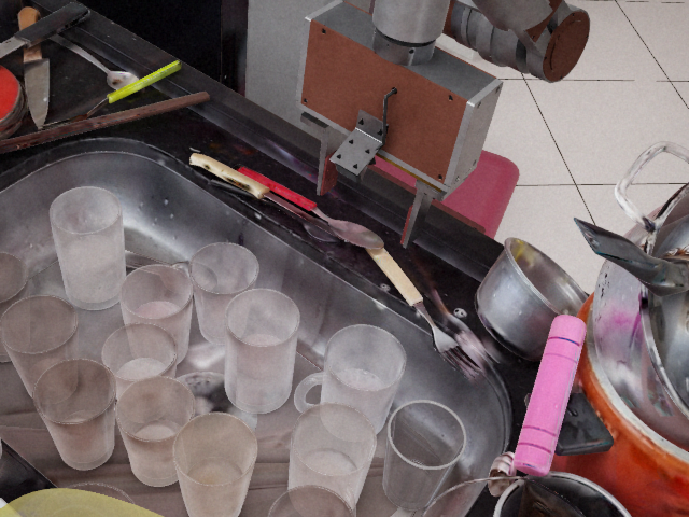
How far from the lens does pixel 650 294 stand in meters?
0.546

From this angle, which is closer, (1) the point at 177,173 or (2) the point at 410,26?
(2) the point at 410,26

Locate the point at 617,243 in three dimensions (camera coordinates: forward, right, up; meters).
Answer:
(0.477, 0.153, 0.008)

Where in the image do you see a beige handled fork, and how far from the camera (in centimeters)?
(446,341), 80.0 centimeters

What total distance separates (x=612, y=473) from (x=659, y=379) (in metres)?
0.097

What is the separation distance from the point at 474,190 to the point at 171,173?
1.441 m

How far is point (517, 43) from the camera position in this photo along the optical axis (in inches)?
31.81

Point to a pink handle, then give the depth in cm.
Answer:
[542,427], 55.0 cm

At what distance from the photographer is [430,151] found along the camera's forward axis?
0.640 meters

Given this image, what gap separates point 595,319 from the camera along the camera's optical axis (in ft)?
1.939

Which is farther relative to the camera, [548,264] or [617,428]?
[548,264]

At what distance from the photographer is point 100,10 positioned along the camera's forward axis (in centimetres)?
190.6

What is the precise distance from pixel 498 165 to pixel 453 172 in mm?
1778

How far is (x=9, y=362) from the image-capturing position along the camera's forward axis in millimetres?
869

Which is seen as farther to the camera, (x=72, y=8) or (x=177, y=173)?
(x=72, y=8)

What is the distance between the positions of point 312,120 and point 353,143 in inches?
2.32

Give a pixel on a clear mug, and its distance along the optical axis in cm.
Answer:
(365,380), 86.1 cm

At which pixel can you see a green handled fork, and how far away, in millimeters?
[178, 65], 993 millimeters

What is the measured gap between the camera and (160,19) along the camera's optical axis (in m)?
1.816

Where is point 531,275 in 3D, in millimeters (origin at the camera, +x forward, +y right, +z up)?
(818, 179, -16)

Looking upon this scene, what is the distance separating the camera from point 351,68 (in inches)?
25.33

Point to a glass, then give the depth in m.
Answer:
(66, 404), 0.792 m
